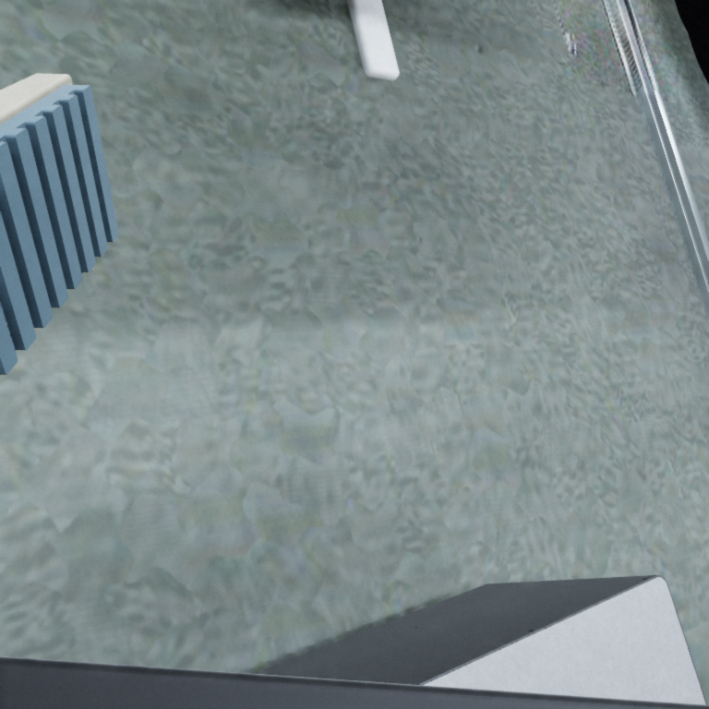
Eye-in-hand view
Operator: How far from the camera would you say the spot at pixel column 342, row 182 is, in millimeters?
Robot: Approximately 1004 mm.
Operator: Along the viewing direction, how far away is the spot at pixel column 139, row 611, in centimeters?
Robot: Its depth is about 70.5 cm.
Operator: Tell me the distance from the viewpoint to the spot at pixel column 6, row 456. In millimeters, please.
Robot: It's about 686 mm away.
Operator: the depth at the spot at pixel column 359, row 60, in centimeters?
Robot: It's about 109.5 cm away.
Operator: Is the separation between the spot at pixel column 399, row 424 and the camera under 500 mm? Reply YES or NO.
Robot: NO
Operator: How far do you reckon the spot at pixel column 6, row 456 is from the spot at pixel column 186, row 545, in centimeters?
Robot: approx 19.8 cm
